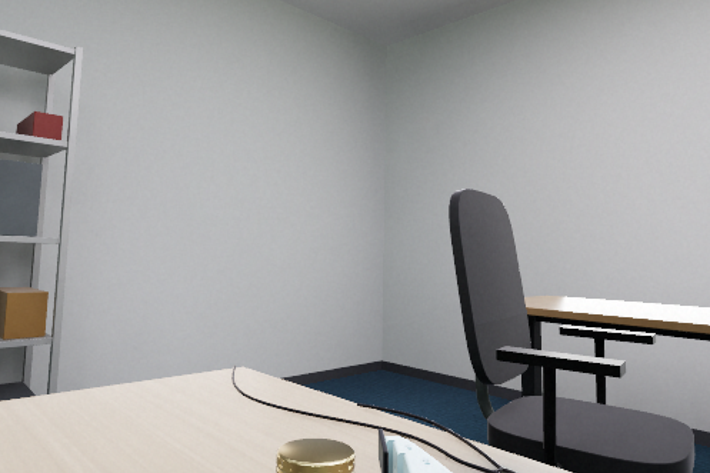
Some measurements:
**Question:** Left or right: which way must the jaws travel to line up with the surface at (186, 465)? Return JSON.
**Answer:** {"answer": "left"}

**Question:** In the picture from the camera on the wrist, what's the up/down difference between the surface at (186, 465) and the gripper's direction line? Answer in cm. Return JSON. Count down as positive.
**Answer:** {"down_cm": 19}

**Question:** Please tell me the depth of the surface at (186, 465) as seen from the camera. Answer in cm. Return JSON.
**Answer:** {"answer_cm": 52}

